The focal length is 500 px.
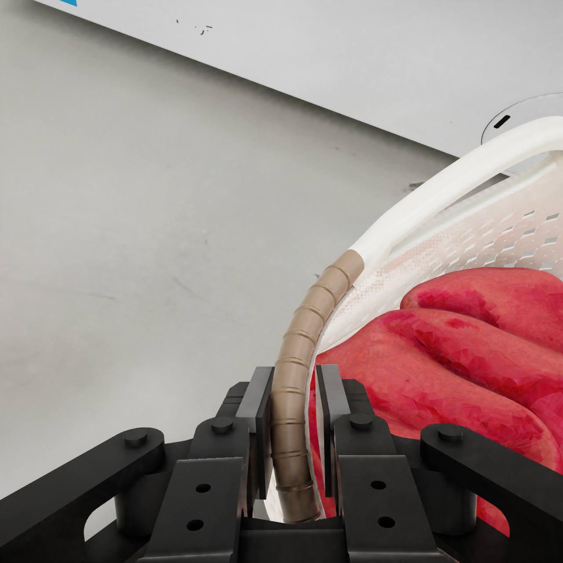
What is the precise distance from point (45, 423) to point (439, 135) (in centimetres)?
40.0

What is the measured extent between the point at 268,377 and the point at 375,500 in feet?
0.225

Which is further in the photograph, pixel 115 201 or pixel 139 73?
pixel 139 73

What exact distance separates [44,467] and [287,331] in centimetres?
26.8

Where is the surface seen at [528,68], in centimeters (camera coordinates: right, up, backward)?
(18.3, 15.9, -36.9)

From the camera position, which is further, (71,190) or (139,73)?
(139,73)

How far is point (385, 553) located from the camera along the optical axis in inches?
2.54

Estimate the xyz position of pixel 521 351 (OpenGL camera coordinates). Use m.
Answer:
(0.104, -0.030, -0.216)

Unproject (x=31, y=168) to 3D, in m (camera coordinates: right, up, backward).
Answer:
(-0.198, 0.089, -0.393)

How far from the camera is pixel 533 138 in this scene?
0.148m

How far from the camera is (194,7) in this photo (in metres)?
0.384

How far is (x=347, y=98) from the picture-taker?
438mm

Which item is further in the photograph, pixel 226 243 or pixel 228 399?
pixel 226 243

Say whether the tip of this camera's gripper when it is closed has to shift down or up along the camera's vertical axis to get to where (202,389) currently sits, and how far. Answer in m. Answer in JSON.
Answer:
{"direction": "down", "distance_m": 0.043}

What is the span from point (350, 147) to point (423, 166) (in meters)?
0.079

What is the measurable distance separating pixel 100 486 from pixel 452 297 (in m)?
0.199

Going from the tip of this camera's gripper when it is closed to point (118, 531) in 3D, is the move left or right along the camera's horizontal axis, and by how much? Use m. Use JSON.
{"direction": "left", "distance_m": 0.040}

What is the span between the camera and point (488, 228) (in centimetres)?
24.0

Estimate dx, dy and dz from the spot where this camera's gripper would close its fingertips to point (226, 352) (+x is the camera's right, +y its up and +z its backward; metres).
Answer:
(-0.047, -0.017, -0.232)

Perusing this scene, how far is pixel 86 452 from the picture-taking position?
0.104 m

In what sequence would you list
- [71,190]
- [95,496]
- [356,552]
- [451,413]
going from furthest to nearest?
[71,190] > [451,413] > [95,496] > [356,552]

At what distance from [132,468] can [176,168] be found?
1.179 feet

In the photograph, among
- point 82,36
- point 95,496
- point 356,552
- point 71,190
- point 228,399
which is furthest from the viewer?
point 82,36

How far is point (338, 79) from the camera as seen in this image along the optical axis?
420 millimetres

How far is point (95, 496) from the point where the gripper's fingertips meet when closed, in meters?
0.070

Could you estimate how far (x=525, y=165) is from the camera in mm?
465

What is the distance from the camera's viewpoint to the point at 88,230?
0.387 metres
